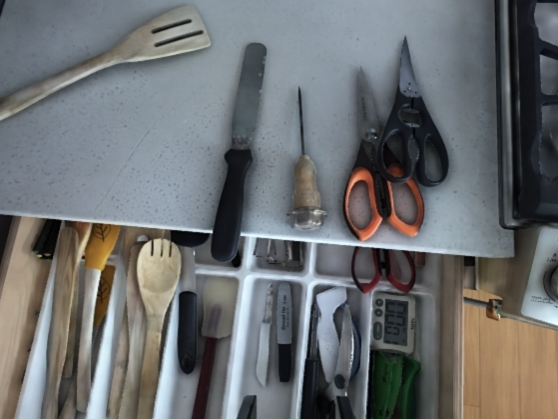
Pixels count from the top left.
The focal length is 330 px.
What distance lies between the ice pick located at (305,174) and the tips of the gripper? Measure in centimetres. 23.8 centimeters
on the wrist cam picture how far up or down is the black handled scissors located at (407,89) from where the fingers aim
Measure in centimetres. 25.8 centimeters up
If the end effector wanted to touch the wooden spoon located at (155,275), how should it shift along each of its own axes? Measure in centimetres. 20.7 centimeters to the left; 2.0 centimeters up; 29.2 centimeters forward
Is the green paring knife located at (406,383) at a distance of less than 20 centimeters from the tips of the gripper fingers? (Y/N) N
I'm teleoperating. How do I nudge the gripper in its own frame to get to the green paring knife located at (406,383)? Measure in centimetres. 15.2 centimeters to the right; 13.6 centimeters down; 30.3 centimeters forward
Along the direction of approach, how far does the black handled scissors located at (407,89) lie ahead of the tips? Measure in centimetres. 21.3 centimeters
